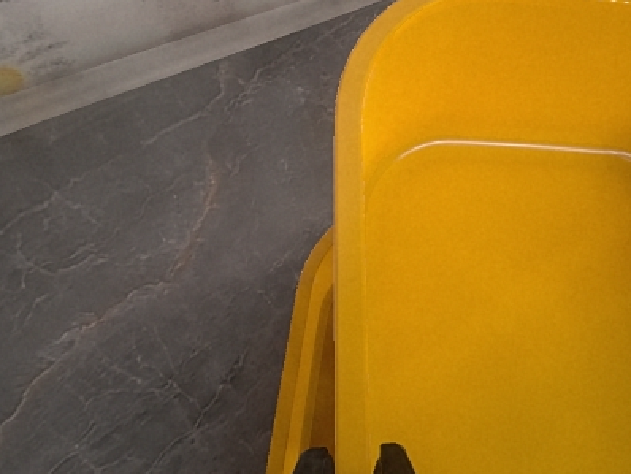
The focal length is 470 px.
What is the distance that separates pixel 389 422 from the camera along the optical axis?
0.462 feet

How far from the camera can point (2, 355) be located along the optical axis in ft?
0.838

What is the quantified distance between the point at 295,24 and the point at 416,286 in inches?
10.38

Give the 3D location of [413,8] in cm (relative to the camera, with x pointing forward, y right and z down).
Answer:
(10.6, 2.4, -5.6)

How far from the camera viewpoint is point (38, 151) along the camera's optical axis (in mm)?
287

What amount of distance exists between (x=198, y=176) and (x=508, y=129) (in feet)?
0.602

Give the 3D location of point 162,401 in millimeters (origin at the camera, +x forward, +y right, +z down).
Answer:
(250, -71, 78)

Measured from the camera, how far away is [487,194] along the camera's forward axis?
0.539ft

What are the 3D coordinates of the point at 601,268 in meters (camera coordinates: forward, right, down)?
(0.158, 0.104, 0.011)

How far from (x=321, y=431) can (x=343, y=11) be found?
291 mm

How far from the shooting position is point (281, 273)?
270mm

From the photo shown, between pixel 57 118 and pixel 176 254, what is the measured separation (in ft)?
0.366

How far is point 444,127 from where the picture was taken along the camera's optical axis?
0.164m

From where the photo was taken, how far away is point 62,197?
279mm

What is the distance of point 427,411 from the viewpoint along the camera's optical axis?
0.467 feet

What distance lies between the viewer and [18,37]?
0.949 ft
